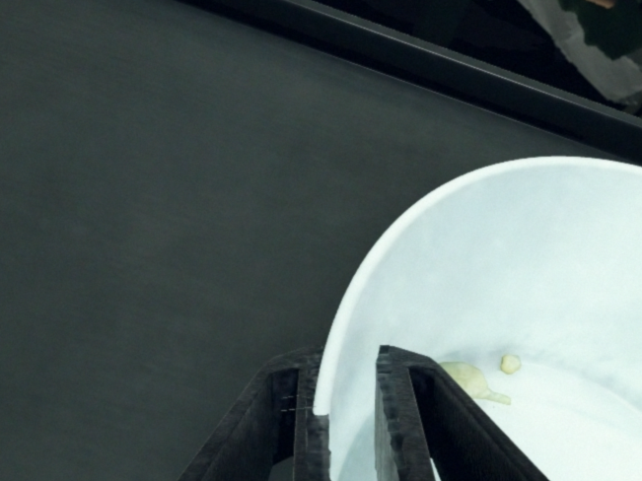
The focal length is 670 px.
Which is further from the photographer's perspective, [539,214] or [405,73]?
[405,73]

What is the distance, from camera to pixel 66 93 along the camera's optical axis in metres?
0.174

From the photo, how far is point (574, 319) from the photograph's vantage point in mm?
135

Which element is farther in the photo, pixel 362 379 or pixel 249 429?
pixel 362 379

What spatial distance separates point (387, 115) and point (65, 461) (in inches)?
5.08

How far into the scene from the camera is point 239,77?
0.639 ft

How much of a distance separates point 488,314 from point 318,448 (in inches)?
2.95

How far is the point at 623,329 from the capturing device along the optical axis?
135mm

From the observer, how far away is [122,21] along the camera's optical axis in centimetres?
19.7

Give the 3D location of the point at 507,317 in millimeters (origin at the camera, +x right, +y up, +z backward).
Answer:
(37, -15, -133)

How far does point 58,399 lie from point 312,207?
7.5 cm

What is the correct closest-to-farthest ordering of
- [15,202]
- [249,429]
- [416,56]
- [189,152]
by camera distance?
[249,429] → [15,202] → [189,152] → [416,56]

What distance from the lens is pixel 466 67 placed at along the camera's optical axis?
0.205 meters

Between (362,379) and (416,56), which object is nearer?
(362,379)

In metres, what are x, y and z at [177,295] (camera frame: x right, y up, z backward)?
(-0.031, -0.012, -0.146)

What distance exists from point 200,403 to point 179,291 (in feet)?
0.086

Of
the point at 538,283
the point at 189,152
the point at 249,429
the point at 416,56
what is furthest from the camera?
the point at 416,56

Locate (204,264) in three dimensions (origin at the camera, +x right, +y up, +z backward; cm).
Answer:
(-2.6, -0.5, -15.3)

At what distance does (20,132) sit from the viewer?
162mm

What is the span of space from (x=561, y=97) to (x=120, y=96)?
0.428ft

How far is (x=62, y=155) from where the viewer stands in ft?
0.529

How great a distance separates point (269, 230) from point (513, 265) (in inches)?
2.47

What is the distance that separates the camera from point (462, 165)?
0.196m
